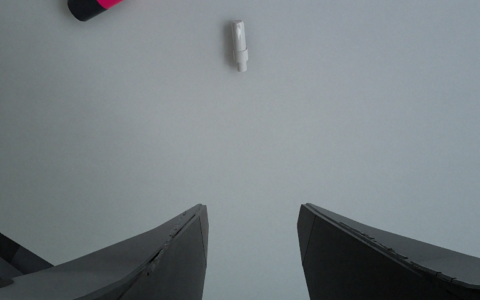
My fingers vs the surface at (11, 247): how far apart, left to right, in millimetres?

left: 217 millimetres

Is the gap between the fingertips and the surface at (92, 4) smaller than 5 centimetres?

nope

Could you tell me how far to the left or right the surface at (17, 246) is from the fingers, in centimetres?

left: 21.0 centimetres

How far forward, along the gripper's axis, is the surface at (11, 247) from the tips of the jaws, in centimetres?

11.0 centimetres

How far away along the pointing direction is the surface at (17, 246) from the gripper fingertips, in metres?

0.109 metres

